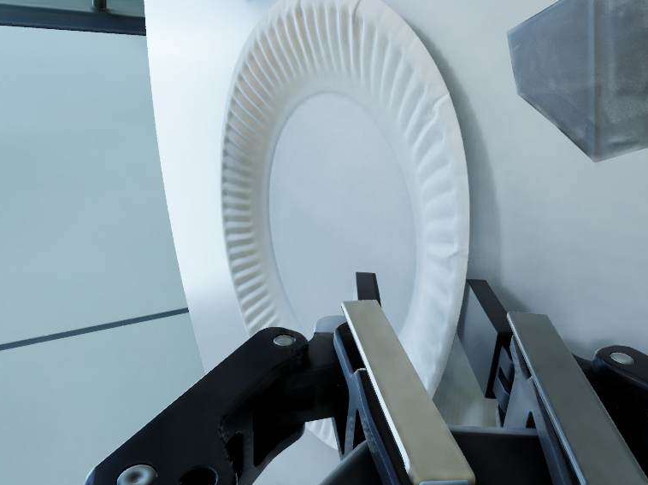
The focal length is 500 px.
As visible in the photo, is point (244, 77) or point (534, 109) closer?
point (534, 109)

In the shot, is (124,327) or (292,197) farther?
(124,327)

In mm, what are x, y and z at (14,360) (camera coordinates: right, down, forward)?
(-442, 169, 717)

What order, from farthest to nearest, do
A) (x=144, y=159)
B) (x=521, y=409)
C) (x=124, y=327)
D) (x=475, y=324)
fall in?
(x=144, y=159) > (x=124, y=327) > (x=475, y=324) > (x=521, y=409)

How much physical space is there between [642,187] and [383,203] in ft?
0.350

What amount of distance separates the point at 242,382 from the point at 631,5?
130mm

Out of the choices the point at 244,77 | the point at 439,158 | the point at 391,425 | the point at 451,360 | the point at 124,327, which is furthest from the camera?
the point at 124,327

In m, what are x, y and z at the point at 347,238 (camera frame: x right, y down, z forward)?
(0.012, -0.002, 0.248)

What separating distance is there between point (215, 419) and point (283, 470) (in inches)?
12.23

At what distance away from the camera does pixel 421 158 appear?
0.187 m

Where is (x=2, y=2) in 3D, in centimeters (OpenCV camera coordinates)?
(-87.4, -65.5, 140.3)

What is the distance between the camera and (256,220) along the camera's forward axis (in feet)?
1.081

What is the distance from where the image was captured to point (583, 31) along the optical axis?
5.39 inches

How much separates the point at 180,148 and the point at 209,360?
20.9 cm

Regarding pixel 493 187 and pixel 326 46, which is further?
pixel 326 46

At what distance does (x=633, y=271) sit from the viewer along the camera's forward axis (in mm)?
133

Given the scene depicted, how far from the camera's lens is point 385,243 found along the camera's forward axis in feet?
0.729

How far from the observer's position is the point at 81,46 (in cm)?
136.1

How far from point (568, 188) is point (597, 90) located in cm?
2.7

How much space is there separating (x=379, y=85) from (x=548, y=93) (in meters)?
0.073

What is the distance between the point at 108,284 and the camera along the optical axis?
85.4cm

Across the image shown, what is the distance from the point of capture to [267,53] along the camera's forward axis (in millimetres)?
266

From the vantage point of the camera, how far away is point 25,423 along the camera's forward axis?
662 millimetres
